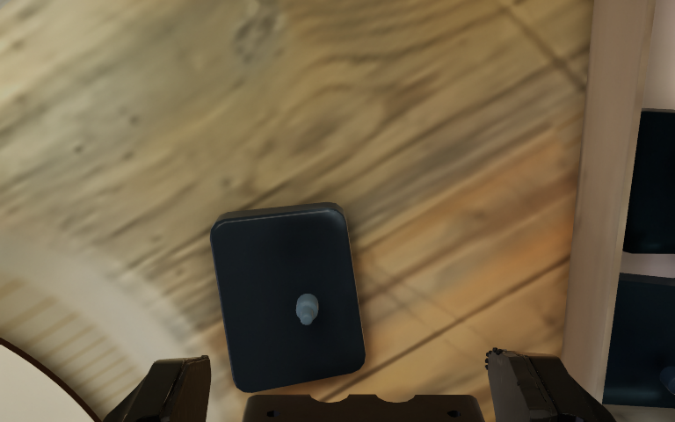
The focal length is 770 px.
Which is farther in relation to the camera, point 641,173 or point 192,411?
point 641,173

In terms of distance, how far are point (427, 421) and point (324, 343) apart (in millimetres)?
158

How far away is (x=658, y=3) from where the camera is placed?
24.8cm

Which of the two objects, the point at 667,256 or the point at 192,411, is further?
the point at 667,256

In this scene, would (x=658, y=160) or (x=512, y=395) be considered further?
(x=658, y=160)

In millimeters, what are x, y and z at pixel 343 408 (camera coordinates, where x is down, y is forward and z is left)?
(29, 112, -1)

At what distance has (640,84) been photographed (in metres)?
0.209

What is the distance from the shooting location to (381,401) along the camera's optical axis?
114mm

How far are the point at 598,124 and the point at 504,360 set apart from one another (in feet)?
0.346

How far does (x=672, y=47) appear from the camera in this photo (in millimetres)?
252

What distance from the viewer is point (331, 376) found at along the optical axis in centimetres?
26.8

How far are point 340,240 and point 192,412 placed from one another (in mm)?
100

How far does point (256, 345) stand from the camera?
26.4 centimetres

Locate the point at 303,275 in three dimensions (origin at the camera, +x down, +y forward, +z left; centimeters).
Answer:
(2.2, 25.9, 1.1)

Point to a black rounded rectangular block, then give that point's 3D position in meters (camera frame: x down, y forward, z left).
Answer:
(273, 300), at (0.030, 0.261, 0.022)

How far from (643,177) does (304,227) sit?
112 millimetres

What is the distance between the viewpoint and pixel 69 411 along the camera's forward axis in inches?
10.23

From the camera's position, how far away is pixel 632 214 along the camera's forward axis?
25.3 cm
